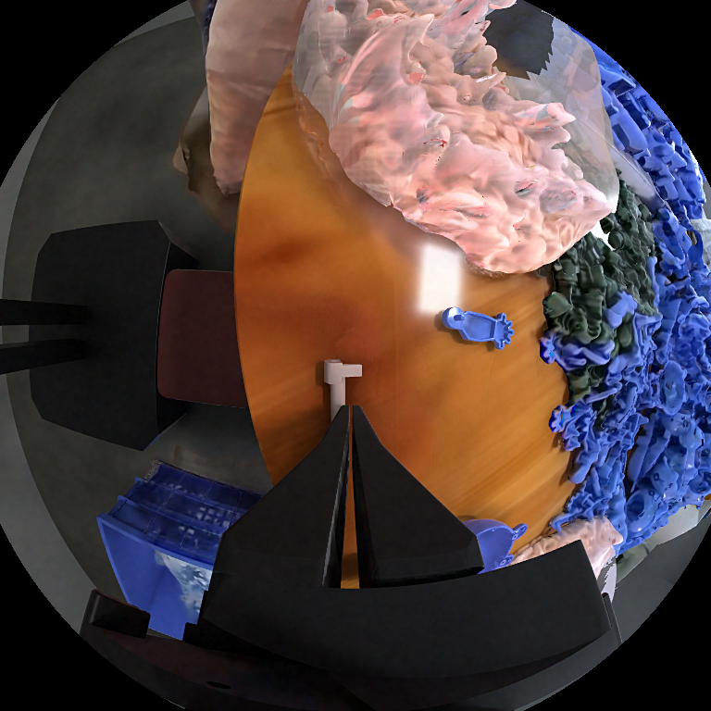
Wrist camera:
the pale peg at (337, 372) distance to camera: 11.0 centimeters
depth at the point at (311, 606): 2.8 centimeters
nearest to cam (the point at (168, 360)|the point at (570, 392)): the point at (570, 392)
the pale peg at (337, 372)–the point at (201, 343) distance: 50.6 centimeters
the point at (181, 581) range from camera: 60.7 centimeters
